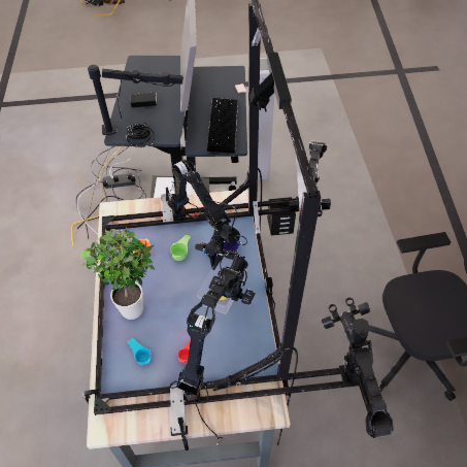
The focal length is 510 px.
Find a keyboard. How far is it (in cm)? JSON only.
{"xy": [220, 126], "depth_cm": 281.8}
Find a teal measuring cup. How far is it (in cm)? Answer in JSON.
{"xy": [140, 359], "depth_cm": 210.1}
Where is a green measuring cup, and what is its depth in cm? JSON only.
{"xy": [179, 255], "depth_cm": 241.4}
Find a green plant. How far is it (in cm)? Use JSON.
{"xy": [123, 292], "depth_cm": 216.3}
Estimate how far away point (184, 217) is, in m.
2.504
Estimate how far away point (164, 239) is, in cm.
247.4
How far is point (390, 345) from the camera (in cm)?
303.3
